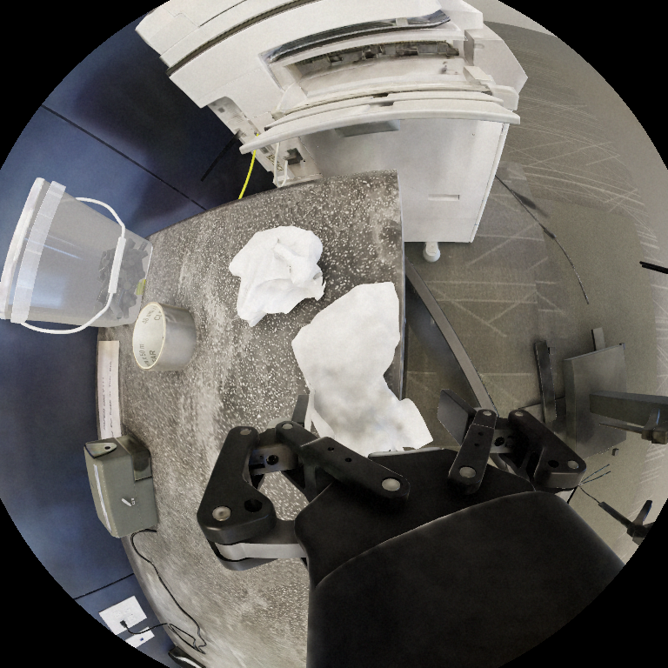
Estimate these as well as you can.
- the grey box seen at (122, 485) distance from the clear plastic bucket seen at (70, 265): 32.1 cm.
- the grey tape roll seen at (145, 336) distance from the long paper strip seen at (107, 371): 23.2 cm.
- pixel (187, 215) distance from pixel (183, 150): 22.9 cm.
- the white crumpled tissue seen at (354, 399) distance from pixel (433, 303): 27.6 cm.
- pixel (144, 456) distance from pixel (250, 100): 70.7 cm.
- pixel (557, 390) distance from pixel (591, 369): 18.8 cm.
